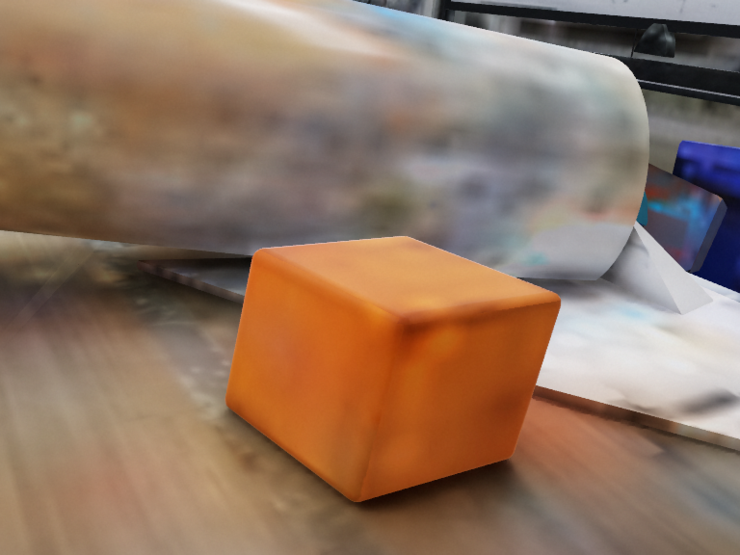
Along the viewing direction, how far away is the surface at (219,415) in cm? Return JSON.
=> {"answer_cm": 21.8}
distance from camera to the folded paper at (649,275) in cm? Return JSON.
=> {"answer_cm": 32.5}
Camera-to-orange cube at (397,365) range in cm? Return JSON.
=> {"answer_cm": 17.3}
